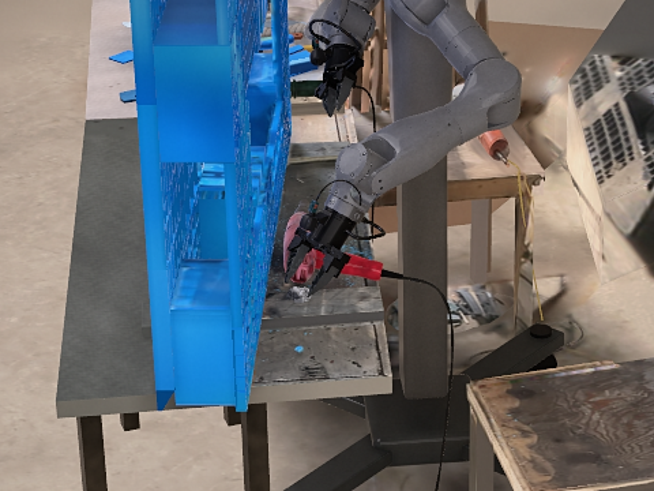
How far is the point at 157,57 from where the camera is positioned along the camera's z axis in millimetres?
3556

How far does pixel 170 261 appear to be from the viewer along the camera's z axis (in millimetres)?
3788

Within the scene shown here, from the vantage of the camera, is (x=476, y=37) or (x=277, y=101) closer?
(x=476, y=37)

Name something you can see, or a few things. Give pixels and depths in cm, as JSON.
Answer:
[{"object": "red heat gun", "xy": [361, 265], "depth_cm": 429.9}, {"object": "blue plastic pallet", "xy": [209, 266], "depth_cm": 391.3}, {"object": "grey board", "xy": [307, 313], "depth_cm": 415.7}]

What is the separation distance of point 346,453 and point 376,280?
31.76 inches

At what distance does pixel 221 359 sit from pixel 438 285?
3.897 feet

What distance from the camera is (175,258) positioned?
3.867 meters

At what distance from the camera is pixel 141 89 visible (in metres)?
3.582

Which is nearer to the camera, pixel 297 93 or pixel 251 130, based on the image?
pixel 251 130

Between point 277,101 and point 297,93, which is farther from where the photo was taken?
point 297,93

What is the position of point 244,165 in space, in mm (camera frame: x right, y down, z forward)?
(-141, -137, 3820)

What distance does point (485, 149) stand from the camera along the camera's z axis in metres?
5.518

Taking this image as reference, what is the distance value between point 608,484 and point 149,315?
3.046 ft

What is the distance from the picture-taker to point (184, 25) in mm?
3617

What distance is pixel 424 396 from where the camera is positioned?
5.047 metres

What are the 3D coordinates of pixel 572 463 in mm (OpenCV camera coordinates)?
(477, 421, 4312)

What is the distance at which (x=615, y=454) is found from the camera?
4335mm

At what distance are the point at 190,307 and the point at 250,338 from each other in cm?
18.7
